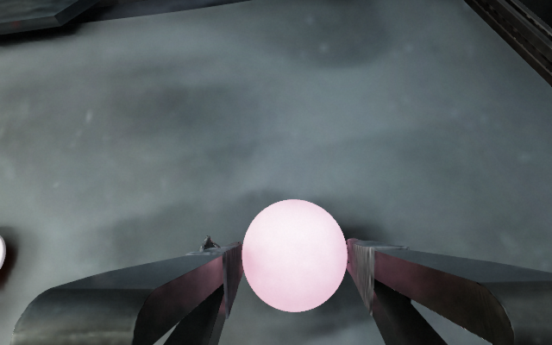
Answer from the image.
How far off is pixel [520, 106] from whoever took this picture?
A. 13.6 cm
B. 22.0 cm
B
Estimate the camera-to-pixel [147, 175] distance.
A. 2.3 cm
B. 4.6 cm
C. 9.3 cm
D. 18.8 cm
D
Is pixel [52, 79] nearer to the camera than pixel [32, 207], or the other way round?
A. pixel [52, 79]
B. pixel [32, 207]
B
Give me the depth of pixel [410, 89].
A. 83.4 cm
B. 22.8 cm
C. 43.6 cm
B
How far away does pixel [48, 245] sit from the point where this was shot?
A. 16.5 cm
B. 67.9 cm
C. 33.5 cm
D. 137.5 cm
A
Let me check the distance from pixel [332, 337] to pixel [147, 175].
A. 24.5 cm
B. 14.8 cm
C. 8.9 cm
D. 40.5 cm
B
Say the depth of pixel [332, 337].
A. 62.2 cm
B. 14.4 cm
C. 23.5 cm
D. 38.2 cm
B
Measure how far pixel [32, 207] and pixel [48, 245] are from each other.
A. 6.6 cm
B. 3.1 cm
B
